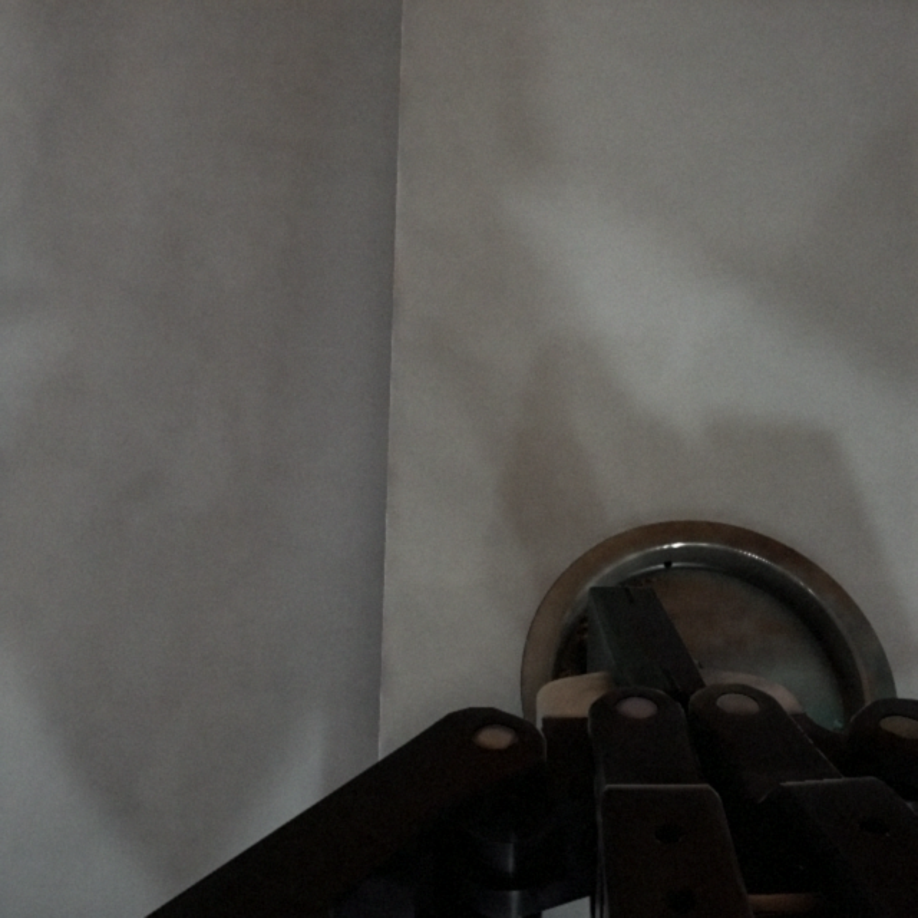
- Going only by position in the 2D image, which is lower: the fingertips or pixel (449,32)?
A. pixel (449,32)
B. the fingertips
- B. the fingertips
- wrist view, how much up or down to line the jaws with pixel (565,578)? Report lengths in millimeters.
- 9 millimetres up.
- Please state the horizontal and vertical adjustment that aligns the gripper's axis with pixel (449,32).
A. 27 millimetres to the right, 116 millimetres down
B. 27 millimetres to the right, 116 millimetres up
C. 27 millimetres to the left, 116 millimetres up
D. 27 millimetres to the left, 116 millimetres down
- C. 27 millimetres to the left, 116 millimetres up
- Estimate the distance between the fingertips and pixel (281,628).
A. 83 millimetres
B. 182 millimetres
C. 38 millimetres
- A. 83 millimetres
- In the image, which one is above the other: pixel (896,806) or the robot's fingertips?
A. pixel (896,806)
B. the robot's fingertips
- B. the robot's fingertips
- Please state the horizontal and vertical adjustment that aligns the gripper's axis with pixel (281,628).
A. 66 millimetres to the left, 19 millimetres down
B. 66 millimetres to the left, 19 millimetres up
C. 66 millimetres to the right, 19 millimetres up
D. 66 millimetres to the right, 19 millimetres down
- A. 66 millimetres to the left, 19 millimetres down
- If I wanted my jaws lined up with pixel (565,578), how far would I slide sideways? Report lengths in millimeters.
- 8 millimetres to the left.
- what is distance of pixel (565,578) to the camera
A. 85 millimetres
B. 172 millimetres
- B. 172 millimetres
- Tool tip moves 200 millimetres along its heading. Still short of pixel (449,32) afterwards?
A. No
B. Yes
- A. No
